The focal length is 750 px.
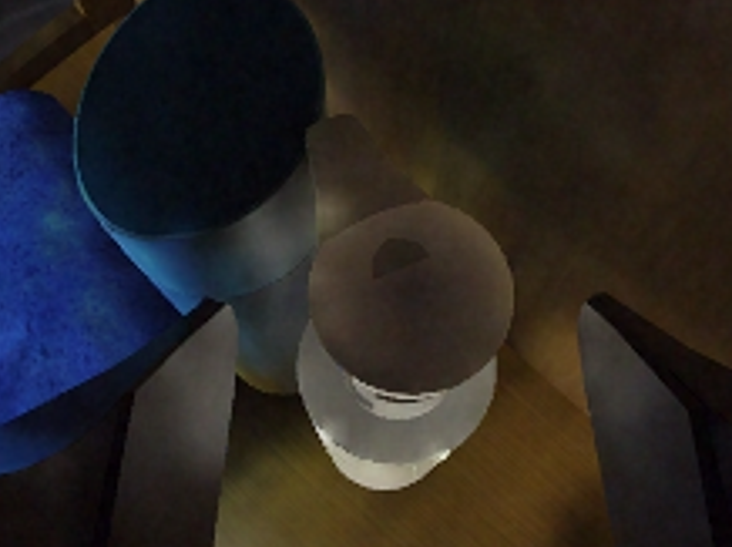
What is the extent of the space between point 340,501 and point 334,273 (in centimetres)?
18.6

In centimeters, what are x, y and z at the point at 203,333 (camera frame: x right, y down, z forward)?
(-2.8, 1.1, 12.8)

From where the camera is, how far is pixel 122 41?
0.141 metres

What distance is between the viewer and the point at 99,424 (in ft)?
0.297

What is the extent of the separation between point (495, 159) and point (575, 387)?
11.9 cm

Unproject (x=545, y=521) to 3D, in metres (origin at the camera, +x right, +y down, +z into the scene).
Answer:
(0.068, 0.097, 0.274)

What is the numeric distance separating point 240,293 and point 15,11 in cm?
119.1

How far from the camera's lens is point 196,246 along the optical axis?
0.133 metres

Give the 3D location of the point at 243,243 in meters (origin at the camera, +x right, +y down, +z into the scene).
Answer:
(-0.023, -0.005, 0.138)

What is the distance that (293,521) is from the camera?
0.276m

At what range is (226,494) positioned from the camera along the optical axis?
0.279 metres

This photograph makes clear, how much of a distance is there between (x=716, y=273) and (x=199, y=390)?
109 mm

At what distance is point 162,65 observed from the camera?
0.446 ft

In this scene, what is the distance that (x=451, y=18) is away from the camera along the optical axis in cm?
15.8

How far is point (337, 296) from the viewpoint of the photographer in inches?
4.46

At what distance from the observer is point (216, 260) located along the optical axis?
14.1 cm
